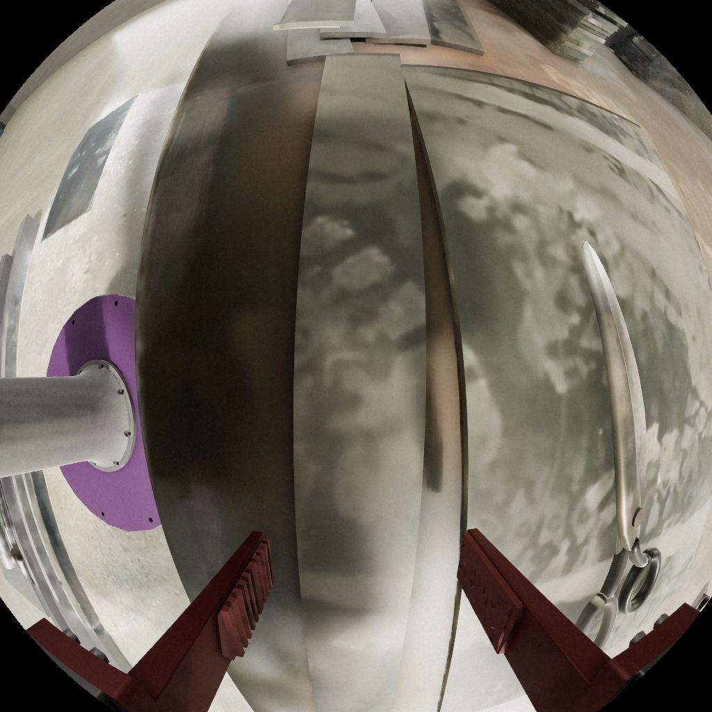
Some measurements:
Depth comparison between the long grey strip at x=352, y=469 and the dark rectangular mat at x=60, y=215: which is farther? Use a full sentence.
Answer: Of the long grey strip at x=352, y=469 and the dark rectangular mat at x=60, y=215, the one sitting further away is the dark rectangular mat.
Where along the depth axis is the surface at x=421, y=325, counting from the camera, in m? Use a full sentence.
Answer: In camera coordinates, the surface at x=421, y=325 has a depth of 0.116 metres.
Which lies at a shorter distance from the camera: the surface at x=328, y=653 or the surface at x=530, y=88? Use a full sentence.
Answer: Depth-wise, of the surface at x=328, y=653 and the surface at x=530, y=88, the nearer is the surface at x=328, y=653.
does the surface at x=606, y=270 exceed 0.2 metres in distance from the camera
Answer yes or no.
Answer: No.
How far into the scene is the surface at x=71, y=430, counting from the camera, in m? Use a full sentence.
Answer: The distance from the camera to the surface at x=71, y=430 comes out to 0.331 metres.
